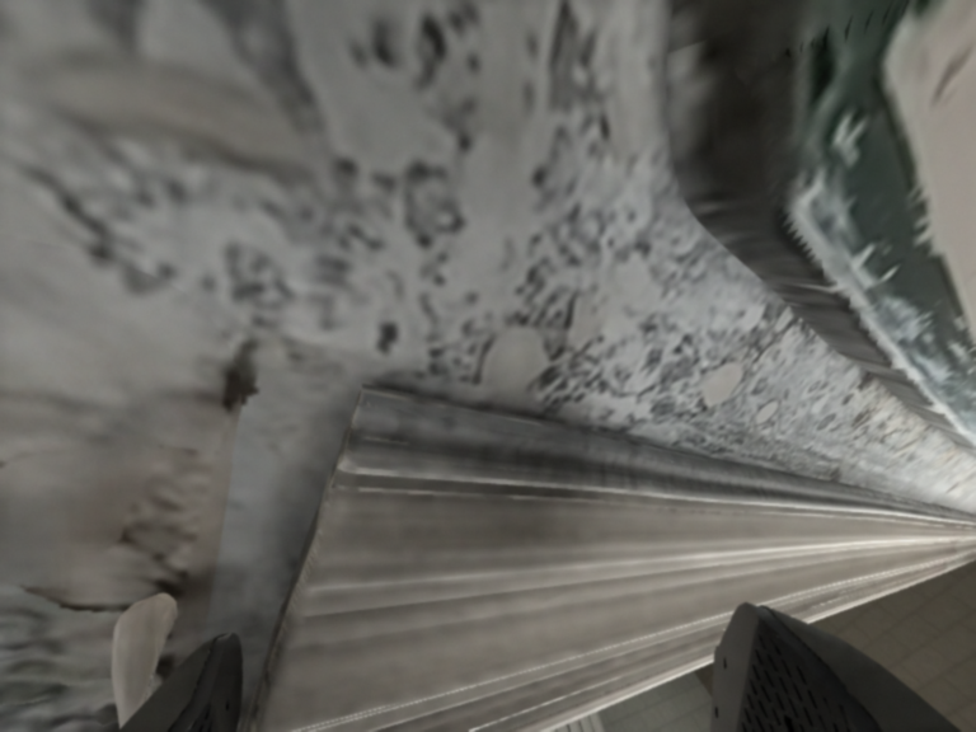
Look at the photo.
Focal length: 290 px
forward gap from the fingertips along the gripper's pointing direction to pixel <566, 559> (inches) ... 0.5
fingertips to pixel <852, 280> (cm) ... 12.4
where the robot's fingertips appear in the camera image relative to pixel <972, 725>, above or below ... above
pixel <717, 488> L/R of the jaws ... right
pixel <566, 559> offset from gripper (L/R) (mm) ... right by 27
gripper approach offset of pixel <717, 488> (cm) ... 4.2
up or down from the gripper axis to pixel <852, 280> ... up
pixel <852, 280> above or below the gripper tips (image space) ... above
